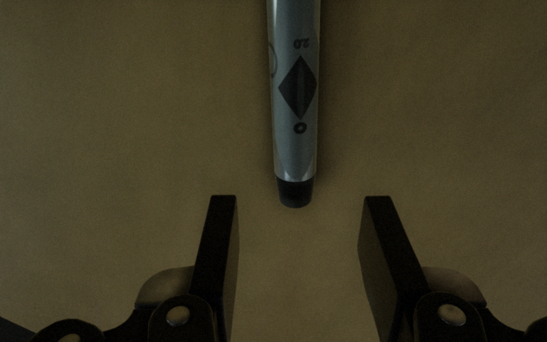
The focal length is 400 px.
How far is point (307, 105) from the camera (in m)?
0.123
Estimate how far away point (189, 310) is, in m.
0.076
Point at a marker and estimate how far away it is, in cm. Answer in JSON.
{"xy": [296, 17], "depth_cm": 10.7}
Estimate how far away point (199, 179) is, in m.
0.156
